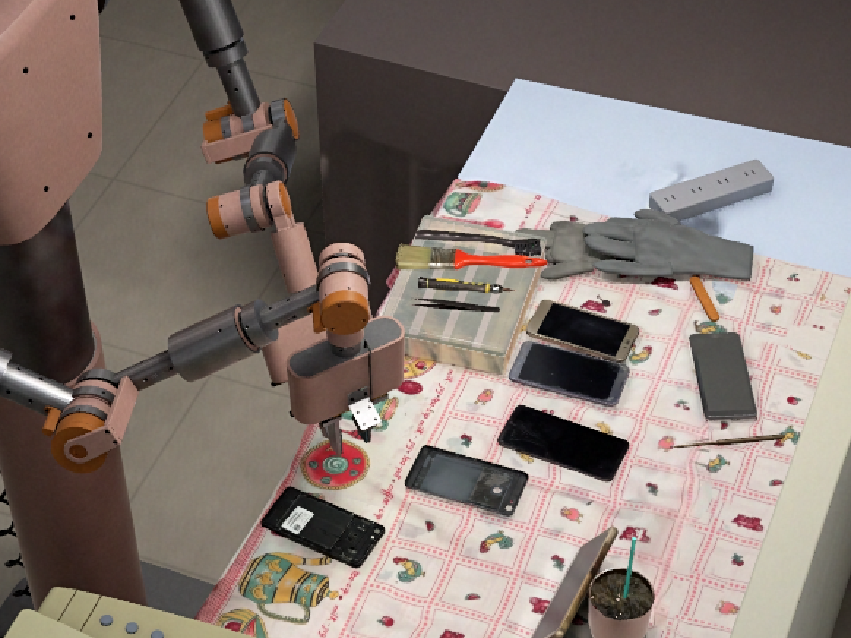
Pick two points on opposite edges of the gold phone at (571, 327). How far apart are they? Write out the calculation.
True size ≈ 14.8 cm
Edge pixels: (533, 316), (632, 346)
Size in the image = √((632 - 533)² + (346 - 316)²) = 103 px
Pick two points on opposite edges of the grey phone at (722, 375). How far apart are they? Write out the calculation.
True size ≈ 7.4 cm
Edge pixels: (697, 381), (748, 370)
Size in the image = √((748 - 697)² + (381 - 370)²) = 52 px
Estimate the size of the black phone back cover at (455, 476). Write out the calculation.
True size ≈ 15.2 cm
Edge pixels: (412, 464), (521, 495)
Size in the image = √((521 - 412)² + (495 - 464)²) = 113 px
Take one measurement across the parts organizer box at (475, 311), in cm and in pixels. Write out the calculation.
True size ≈ 19.0 cm
Edge pixels: (390, 294), (523, 321)
Size in the image = √((523 - 390)² + (321 - 294)²) = 136 px
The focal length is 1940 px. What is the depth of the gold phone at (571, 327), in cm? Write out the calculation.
Depth = focal length · true size / size in the image = 1940 · 14.8 / 103 = 278.8 cm
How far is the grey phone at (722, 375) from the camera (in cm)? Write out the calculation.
Depth = focal length · true size / size in the image = 1940 · 7.4 / 52 = 276.1 cm
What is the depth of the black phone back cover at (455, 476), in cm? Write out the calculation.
Depth = focal length · true size / size in the image = 1940 · 15.2 / 113 = 261.0 cm
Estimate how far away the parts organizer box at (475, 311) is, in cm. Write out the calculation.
Depth = focal length · true size / size in the image = 1940 · 19.0 / 136 = 271.0 cm
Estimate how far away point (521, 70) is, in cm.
316.1
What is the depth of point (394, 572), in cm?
242.6
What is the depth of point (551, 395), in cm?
264.3
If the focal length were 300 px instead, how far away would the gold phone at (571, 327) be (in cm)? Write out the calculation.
Depth = focal length · true size / size in the image = 300 · 14.8 / 103 = 43.1 cm
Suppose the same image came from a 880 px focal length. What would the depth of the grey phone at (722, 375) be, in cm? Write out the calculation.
Depth = focal length · true size / size in the image = 880 · 7.4 / 52 = 125.2 cm
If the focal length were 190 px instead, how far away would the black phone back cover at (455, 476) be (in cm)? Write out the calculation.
Depth = focal length · true size / size in the image = 190 · 15.2 / 113 = 25.6 cm
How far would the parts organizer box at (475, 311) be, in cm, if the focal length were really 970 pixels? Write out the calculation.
Depth = focal length · true size / size in the image = 970 · 19.0 / 136 = 135.5 cm
